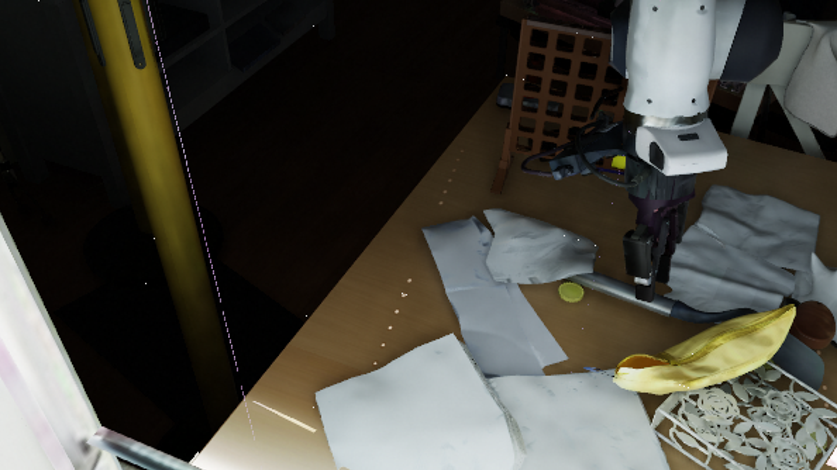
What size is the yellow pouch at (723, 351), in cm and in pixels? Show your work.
Actual span ≈ 18.8 cm
Opposite edges: (621, 388), (788, 328)
Span in pixels = sqrt((788 - 621)^2 + (388 - 328)^2) = 177 px
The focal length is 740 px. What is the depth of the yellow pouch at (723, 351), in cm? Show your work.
Depth = focal length * actual span / span in pixels = 740 * 18.8 / 177 = 78.6 cm
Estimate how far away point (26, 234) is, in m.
2.033
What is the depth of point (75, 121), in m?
1.973
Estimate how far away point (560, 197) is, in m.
1.094
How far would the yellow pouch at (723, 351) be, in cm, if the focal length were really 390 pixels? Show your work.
Depth = focal length * actual span / span in pixels = 390 * 18.8 / 177 = 41.4 cm
